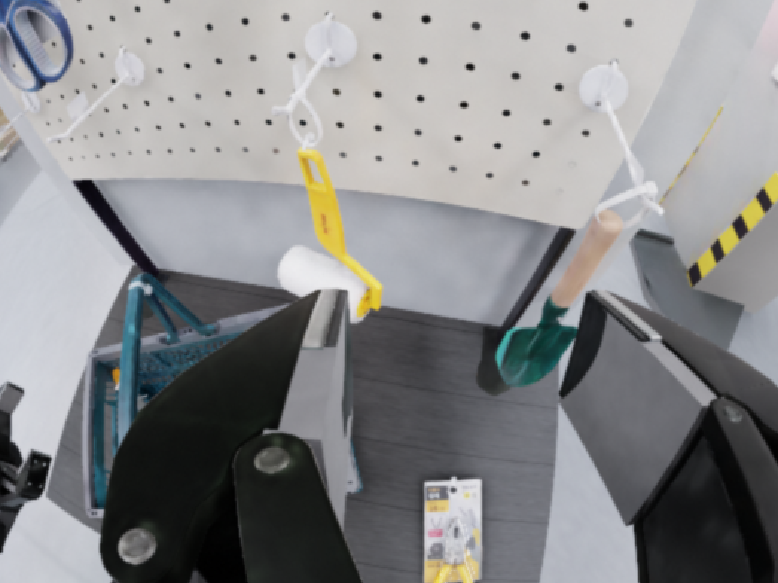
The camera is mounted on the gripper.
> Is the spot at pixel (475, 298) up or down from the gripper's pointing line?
down
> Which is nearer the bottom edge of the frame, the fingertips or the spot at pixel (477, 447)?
the spot at pixel (477, 447)
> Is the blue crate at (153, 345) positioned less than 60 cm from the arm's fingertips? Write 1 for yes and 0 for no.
1
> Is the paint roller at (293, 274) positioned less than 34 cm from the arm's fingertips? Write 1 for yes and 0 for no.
1
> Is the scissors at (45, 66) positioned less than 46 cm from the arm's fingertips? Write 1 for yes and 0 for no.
1
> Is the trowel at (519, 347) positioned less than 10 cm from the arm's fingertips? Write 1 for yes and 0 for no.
0
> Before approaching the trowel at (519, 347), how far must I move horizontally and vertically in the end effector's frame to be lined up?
9.9 cm to the right, 11.3 cm down
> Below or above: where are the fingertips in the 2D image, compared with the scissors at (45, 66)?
below
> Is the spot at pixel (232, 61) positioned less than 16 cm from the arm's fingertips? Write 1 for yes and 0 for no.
0
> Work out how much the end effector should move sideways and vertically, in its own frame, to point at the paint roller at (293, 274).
8.6 cm to the left, 6.1 cm down
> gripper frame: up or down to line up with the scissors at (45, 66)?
up
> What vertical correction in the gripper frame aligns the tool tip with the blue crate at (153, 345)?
15.3 cm down
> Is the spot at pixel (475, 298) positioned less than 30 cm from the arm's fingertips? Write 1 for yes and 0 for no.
0
